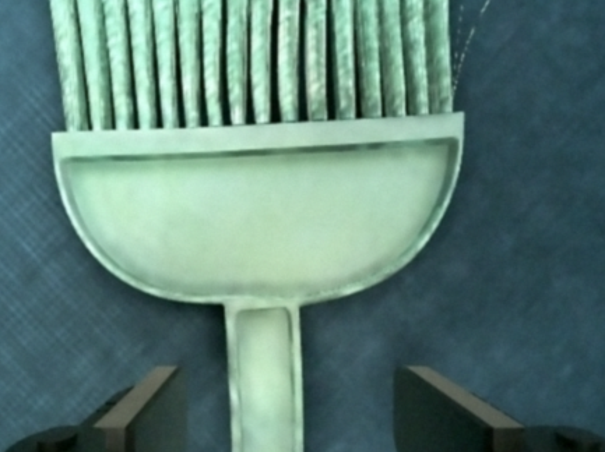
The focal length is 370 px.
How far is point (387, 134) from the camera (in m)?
0.108
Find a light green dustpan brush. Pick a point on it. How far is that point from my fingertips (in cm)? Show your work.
Where the fingertips would meet: at (291, 411), depth ≈ 9.1 cm
Light green dustpan brush: at (200, 223), depth ≈ 11.3 cm
Forward = object depth - fingertip depth = 11.3 - 9.1 = 2.2 cm
Right of the fingertips ≈ -2.6 cm
Down from the fingertips ≈ -4.8 cm
Distance = sqrt(forward^2 + right^2 + down^2) = sqrt(2.2^2 + (-2.6)^2 + (-4.8)^2) = 5.9 cm
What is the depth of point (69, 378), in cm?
12.0
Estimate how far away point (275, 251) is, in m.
0.113
